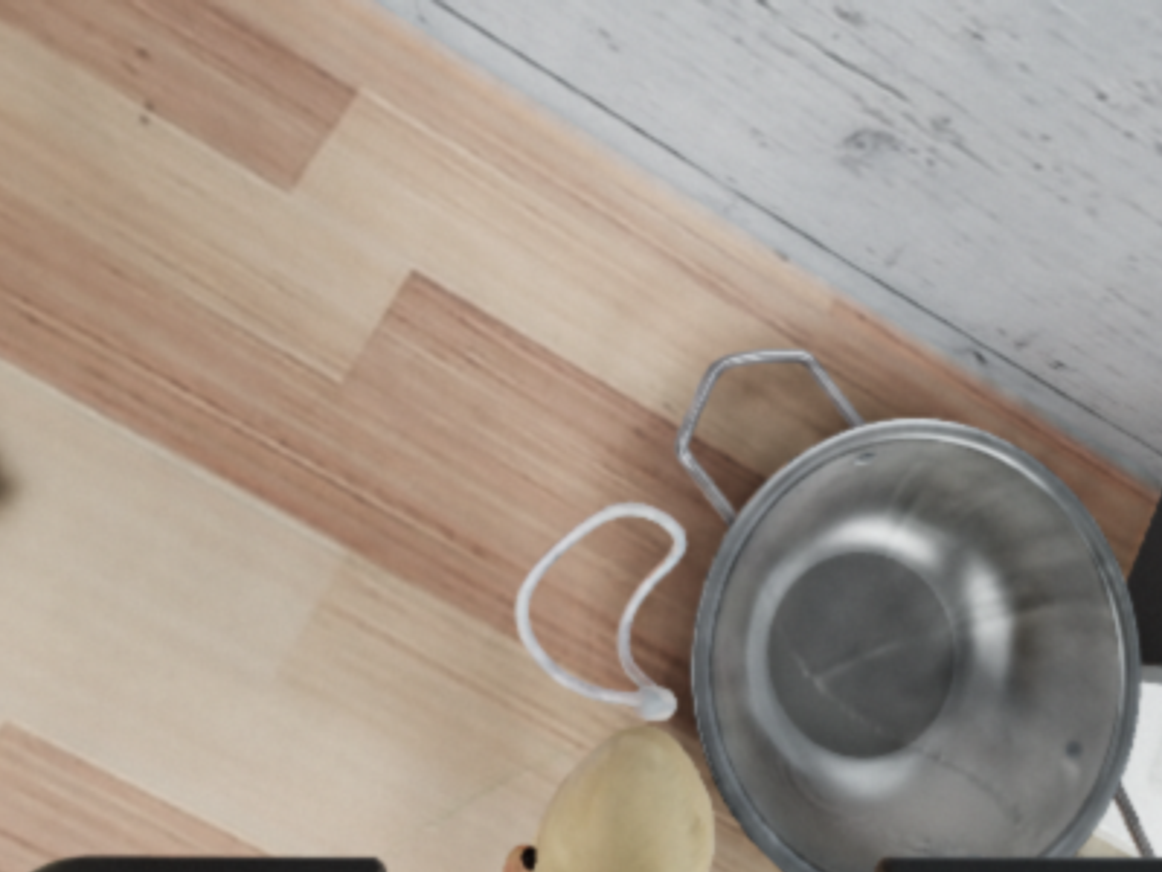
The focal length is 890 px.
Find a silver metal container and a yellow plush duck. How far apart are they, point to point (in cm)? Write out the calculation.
Silver metal container: at (829, 608), depth ≈ 20.7 cm
Yellow plush duck: at (646, 797), depth ≈ 13.0 cm
Difference across the image ≈ 4.8 cm
Depth difference = 20.7 - 13.0 = 7.7 cm
Total distance = √(difference across the image² + depth difference²) = √(4.8² + 7.7²) = 9.1 cm
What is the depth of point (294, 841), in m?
0.180
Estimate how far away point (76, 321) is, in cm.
18.4
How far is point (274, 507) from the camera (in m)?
0.187
